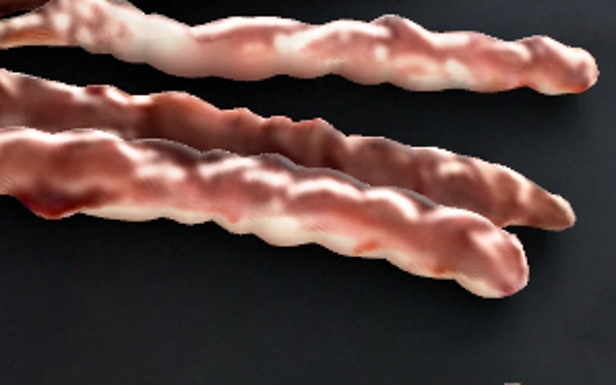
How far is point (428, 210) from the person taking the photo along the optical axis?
0.44m

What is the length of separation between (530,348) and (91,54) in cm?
12.1

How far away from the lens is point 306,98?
1.587ft

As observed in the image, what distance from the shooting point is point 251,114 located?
1.501ft

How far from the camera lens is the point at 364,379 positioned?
1.413 ft

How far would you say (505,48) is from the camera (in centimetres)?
47.9

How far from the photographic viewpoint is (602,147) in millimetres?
480

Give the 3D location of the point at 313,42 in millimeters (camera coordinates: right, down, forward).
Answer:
(1, -33, 478)

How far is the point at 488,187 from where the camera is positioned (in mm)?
452

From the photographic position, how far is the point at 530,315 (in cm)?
44.5

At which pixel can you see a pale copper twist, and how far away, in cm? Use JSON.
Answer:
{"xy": [247, 54], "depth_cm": 47.6}

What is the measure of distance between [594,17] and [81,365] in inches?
6.13

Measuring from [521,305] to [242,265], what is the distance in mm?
57

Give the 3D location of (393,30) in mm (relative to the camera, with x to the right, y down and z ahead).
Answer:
(19, -35, 478)
